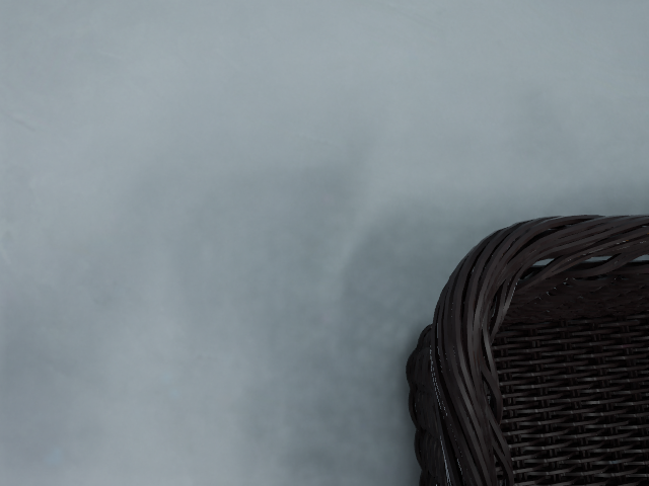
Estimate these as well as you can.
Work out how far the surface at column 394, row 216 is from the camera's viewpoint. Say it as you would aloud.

eleven inches

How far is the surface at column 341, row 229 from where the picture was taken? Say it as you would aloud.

eleven inches

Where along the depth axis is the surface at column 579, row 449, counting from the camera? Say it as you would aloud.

eleven inches

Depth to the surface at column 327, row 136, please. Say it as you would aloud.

eleven inches

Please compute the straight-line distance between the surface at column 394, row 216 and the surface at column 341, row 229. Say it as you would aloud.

one inch

